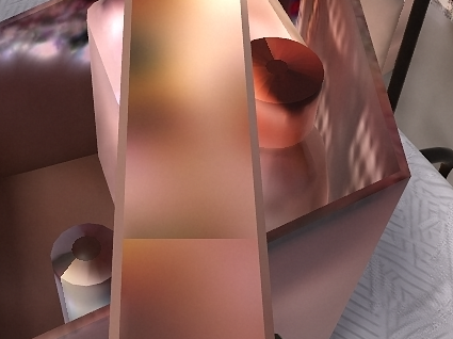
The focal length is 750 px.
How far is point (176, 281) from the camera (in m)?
0.084
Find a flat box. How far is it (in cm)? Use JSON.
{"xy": [187, 321], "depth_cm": 8.1}
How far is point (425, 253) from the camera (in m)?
0.431
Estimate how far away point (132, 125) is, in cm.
9.6
